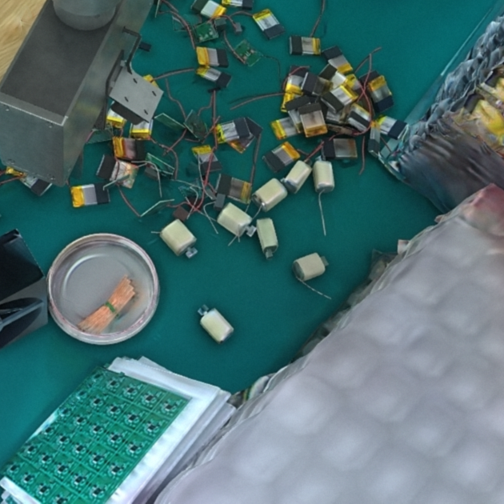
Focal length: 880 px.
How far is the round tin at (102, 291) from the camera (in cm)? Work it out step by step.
True size ≈ 9.2 cm
Opposite edges: (102, 233), (102, 344)
Size in the image = 344 − 233 = 111 px
Distance from the camera = focal length × true size / size in the image = 880 × 9.2 / 111 = 72.9 cm
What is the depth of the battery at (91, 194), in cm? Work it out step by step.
True size ≈ 3.1 cm
Opposite edges: (72, 198), (108, 192)
Size in the image = √((108 − 72)² + (198 − 192)²) = 36 px
Distance from the camera = focal length × true size / size in the image = 880 × 3.1 / 36 = 75.8 cm
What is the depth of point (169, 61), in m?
0.820
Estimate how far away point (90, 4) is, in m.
0.494
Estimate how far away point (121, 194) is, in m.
0.755
